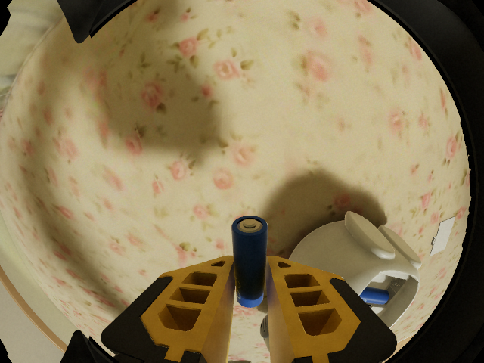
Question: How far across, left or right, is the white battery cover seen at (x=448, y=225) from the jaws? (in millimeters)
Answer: Something like 268 millimetres right.

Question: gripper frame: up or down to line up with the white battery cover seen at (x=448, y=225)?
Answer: It's down in the gripper's frame.

